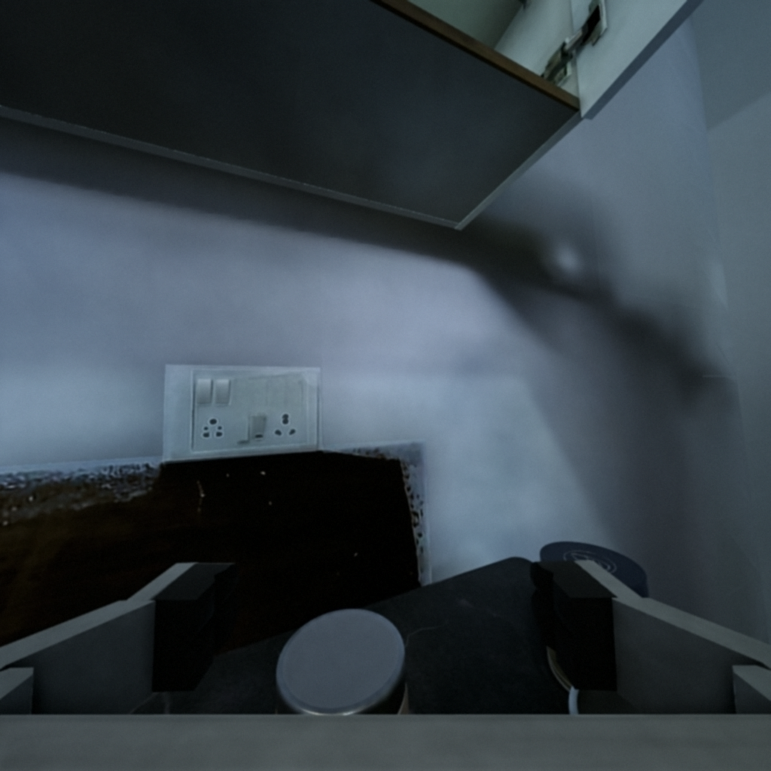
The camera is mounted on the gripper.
### Determine the axial distance between the fingertips and the spot at pixel (599, 554). Reply in plain English.
The fingertips would come level with the spot at pixel (599, 554) after a forward move of 9.3 inches.

### Determine the axial distance between the fingertips and the spot at pixel (306, 647). Reply in plain English.
The fingertips would come level with the spot at pixel (306, 647) after a forward move of 4.6 inches.

### Determine the axial distance between the fingertips and the spot at pixel (348, 637). Reply in plain English.
The fingertips would come level with the spot at pixel (348, 637) after a forward move of 4.9 inches.

### Do you need to move left to be aligned with the spot at pixel (306, 647)?
yes

### The spot at pixel (599, 554) right of the gripper?
yes

### tell me up or down in the wrist image to point at the spot at pixel (306, 647)
Reply in plain English.
To line up on the spot at pixel (306, 647), the camera view shows the gripper should go down.

### What move in the plane normal to the approach direction makes the tool tip face the spot at pixel (348, 637) head-on? Reply in plain English.
Pointing the fingers straight at the spot at pixel (348, 637) calls for a shift of 1.0 inches to the left and 4.2 inches down.

